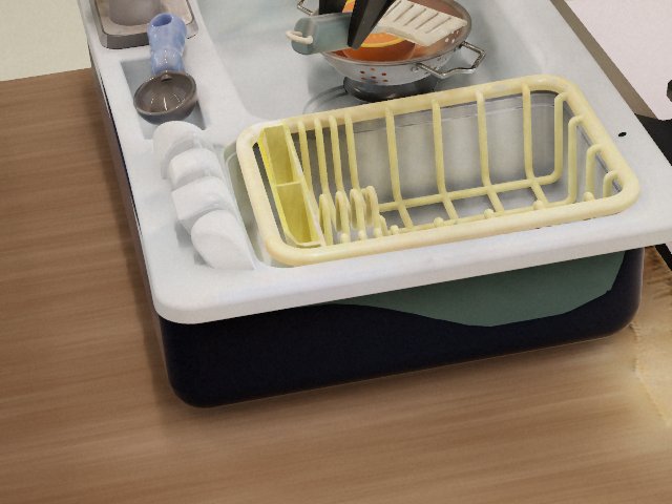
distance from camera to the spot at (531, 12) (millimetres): 1137
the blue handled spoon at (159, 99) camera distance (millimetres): 1084
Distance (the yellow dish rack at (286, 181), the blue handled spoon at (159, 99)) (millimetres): 96
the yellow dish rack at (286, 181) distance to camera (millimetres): 1042
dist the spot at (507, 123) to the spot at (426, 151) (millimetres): 47
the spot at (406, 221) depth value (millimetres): 1039
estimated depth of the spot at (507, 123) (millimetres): 1058
